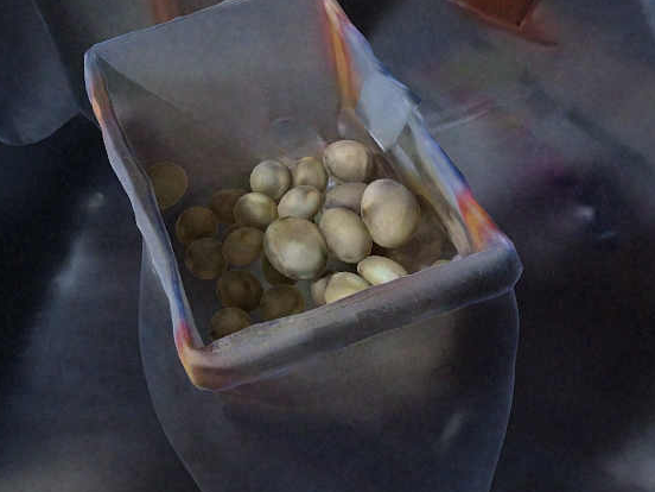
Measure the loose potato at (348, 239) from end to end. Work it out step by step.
Actual size ≈ 4.9 cm
Opposite edges: (333, 208), (359, 262)
Size in pixels = √((359 - 333)² + (262 - 208)²) = 60 px
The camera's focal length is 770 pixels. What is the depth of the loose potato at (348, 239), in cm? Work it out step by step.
Distance from the camera = focal length × actual size / size in pixels = 770 × 4.9 / 60 = 62.9 cm
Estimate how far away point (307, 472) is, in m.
0.602
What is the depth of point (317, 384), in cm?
49.1
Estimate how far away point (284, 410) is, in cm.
50.8
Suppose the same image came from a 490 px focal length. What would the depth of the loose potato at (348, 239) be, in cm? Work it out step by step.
Distance from the camera = focal length × actual size / size in pixels = 490 × 4.9 / 60 = 40.0 cm
